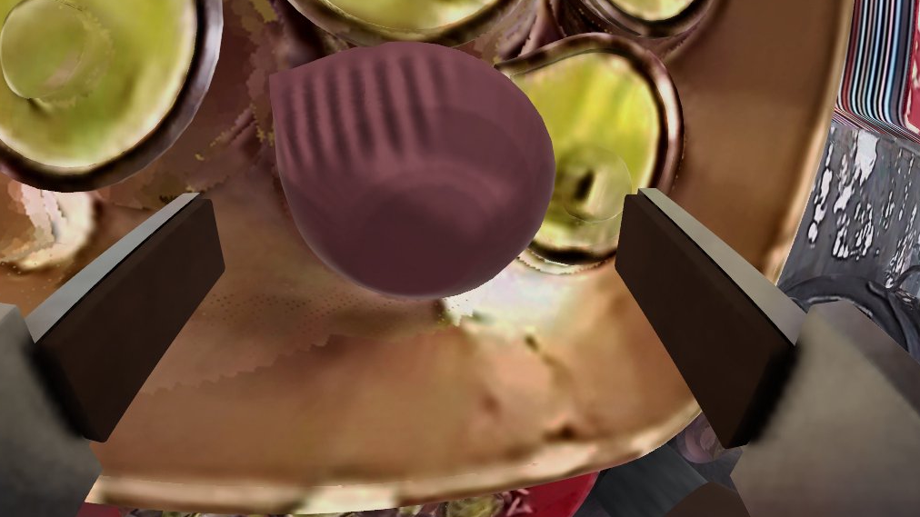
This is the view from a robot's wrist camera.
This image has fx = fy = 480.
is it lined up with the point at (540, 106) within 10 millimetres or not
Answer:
no
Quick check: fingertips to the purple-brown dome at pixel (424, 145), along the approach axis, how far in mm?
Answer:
approximately 13 millimetres
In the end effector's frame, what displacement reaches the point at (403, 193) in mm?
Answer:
left: 3 millimetres, then up: 3 millimetres, then forward: 11 millimetres
